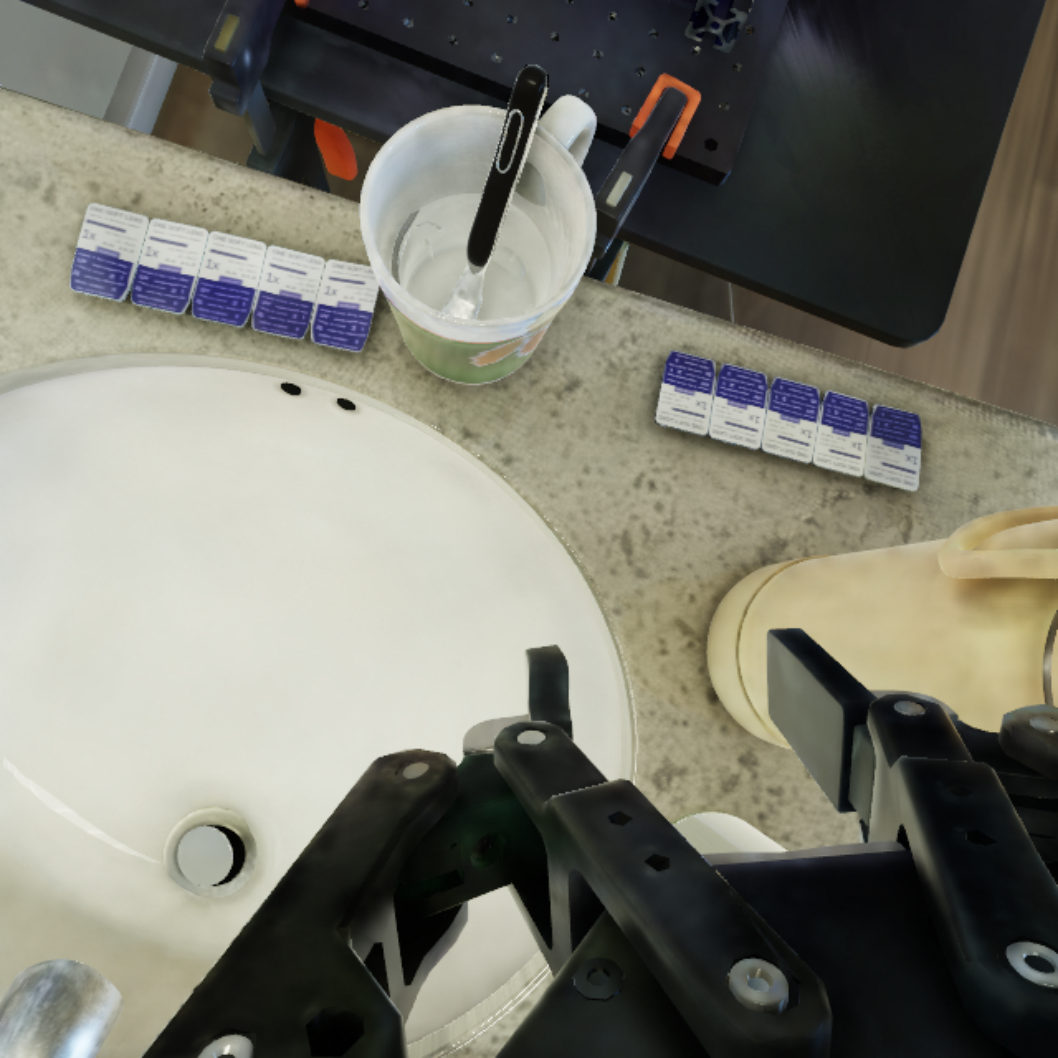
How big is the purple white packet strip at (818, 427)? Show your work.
Real size ≈ 14.7 cm
Endpoints: (661, 386), (920, 454)
Size in the image = √((920 − 661)² + (454 − 386)²) = 268 px
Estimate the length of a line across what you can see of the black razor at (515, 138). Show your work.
Real size ≈ 8.3 cm
Endpoints: (477, 266), (537, 65)
Size in the image = √((537 − 477)² + (266 − 65)²) = 210 px
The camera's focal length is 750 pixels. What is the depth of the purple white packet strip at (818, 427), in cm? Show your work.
Distance from the camera = focal length × real size / size in the image = 750 × 14.7 / 268 = 41.1 cm
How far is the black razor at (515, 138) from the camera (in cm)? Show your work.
Distance from the camera = focal length × real size / size in the image = 750 × 8.3 / 210 = 29.6 cm
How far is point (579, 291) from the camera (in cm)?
40.9
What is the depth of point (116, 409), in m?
0.429
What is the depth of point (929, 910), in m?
0.081
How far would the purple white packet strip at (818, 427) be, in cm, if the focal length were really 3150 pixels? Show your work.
Distance from the camera = focal length × real size / size in the image = 3150 × 14.7 / 268 = 172.8 cm
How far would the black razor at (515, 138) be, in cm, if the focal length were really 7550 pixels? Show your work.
Distance from the camera = focal length × real size / size in the image = 7550 × 8.3 / 210 = 298.4 cm
